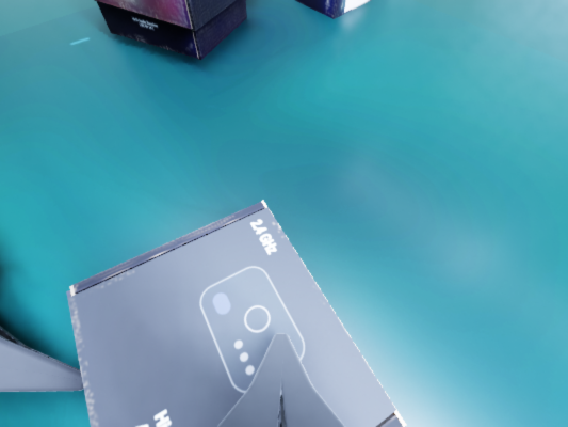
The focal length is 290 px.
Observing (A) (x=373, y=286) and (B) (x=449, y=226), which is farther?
(B) (x=449, y=226)

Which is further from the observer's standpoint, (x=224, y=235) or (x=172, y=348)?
(x=224, y=235)

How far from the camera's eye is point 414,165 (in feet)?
0.691

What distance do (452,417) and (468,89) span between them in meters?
0.258

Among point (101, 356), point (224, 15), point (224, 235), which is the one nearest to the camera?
point (101, 356)

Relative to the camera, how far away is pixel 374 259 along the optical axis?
0.171 m

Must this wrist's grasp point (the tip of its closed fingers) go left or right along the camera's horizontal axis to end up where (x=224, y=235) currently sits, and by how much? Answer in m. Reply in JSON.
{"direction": "left", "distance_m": 0.027}

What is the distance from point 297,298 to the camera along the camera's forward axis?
122mm

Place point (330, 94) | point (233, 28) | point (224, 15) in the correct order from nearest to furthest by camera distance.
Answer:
point (330, 94), point (224, 15), point (233, 28)

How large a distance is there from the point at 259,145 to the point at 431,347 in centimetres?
16.6

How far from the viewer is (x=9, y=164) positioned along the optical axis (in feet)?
0.667

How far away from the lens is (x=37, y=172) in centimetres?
20.0

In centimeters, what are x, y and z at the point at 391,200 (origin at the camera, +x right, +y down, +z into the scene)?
(7.2, -0.9, 19.4)

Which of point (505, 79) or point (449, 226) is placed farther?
point (505, 79)

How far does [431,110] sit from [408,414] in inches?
8.67

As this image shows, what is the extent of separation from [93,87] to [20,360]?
22.9cm

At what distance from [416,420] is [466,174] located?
159mm

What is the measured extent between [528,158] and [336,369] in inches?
8.65

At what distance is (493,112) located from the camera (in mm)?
244

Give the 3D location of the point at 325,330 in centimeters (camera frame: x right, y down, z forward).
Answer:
(1.7, 4.6, 11.5)

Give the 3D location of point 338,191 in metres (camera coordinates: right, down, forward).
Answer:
(0.037, -0.015, 0.197)

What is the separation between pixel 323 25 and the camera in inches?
12.45

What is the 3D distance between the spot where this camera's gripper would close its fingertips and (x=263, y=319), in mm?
14

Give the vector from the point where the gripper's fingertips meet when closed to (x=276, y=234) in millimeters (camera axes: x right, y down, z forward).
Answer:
(-2, -39, 32)

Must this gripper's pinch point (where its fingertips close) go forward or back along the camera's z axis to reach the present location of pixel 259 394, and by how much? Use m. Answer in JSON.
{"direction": "back", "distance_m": 0.039}

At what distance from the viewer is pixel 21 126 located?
0.224 meters

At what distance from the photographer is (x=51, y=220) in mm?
181
